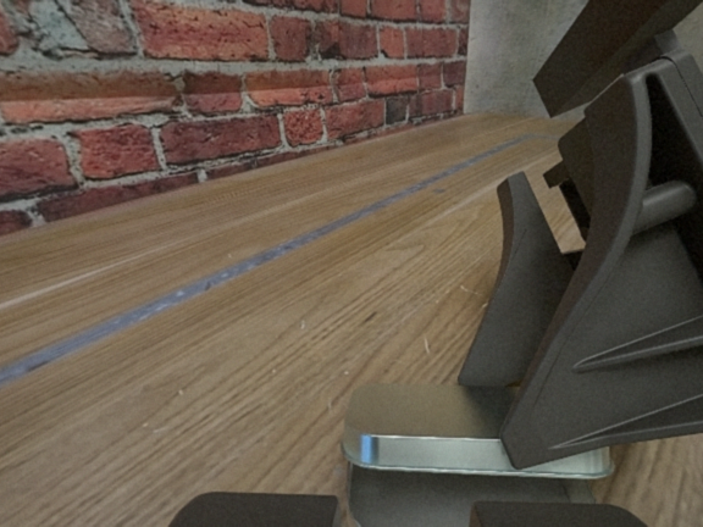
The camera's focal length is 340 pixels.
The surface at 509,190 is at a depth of 0.179 m.
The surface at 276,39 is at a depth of 0.529 m.
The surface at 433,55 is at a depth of 0.838 m.
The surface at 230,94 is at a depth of 0.516 m.
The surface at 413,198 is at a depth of 0.441 m.
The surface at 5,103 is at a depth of 0.377 m.
